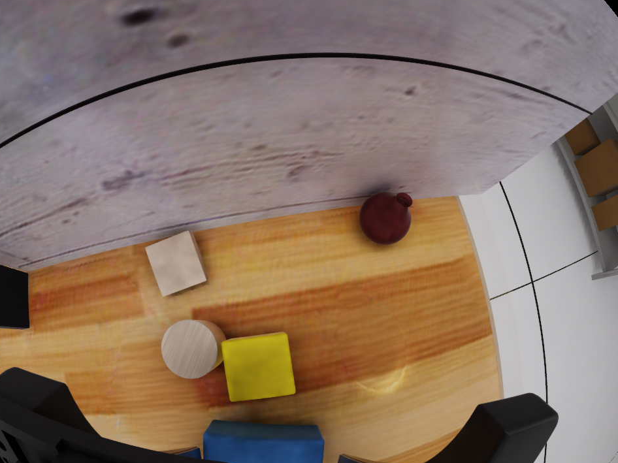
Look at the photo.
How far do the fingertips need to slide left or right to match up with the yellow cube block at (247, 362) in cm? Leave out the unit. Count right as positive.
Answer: -1.0
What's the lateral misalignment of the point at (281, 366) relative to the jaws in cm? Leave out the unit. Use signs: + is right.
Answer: 0.7
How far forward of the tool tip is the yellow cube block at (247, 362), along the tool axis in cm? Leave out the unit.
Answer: 1.6
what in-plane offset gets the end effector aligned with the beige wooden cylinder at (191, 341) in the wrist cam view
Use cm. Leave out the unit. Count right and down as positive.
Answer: (-3.9, -6.1)
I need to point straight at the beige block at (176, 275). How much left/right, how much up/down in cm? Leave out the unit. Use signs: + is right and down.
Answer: (-5.4, -8.8)
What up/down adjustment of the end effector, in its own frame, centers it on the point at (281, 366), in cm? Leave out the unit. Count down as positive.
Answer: -5.2
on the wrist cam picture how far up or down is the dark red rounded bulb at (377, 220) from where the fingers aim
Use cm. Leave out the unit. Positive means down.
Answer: -12.0
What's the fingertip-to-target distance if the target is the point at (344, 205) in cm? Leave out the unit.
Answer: 15.7
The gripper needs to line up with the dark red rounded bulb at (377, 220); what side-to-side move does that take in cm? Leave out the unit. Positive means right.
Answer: 6.0
